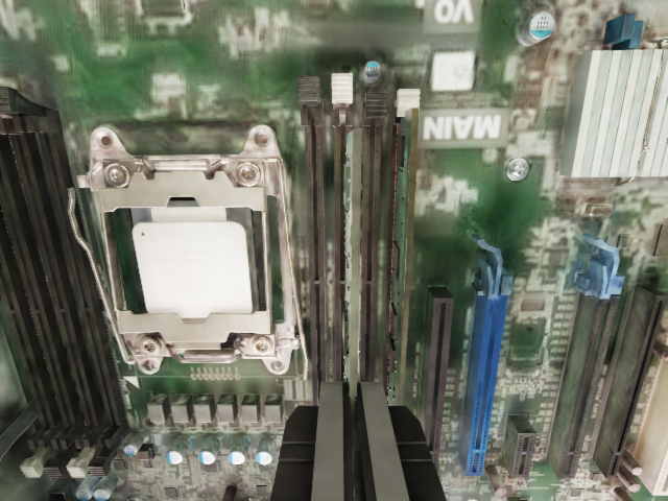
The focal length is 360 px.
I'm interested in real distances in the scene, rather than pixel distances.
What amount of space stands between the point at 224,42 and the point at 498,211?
11.4 cm

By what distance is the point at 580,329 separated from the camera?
0.15 metres

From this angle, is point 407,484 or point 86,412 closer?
point 407,484

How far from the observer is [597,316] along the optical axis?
0.14 metres

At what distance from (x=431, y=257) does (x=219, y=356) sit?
0.10 metres

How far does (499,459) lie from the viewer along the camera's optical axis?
0.17m

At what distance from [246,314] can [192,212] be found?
43 mm

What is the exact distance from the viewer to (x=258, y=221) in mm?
137

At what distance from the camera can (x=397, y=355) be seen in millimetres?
126

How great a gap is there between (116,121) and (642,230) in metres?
0.20

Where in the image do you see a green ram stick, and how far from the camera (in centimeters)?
[356, 154], 6.4 centimeters

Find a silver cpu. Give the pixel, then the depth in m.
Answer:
(185, 248), 0.134 m

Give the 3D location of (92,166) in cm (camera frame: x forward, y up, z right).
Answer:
(12.9, 3.0, -8.6)

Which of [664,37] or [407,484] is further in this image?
[664,37]

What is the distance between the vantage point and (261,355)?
0.15 meters

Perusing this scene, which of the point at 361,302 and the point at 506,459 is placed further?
the point at 506,459

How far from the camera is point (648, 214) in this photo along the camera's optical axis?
0.447ft

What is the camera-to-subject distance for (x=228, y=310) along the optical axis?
14.2 centimetres

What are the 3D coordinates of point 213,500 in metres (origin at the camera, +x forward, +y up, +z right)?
(0.183, -0.126, -0.061)
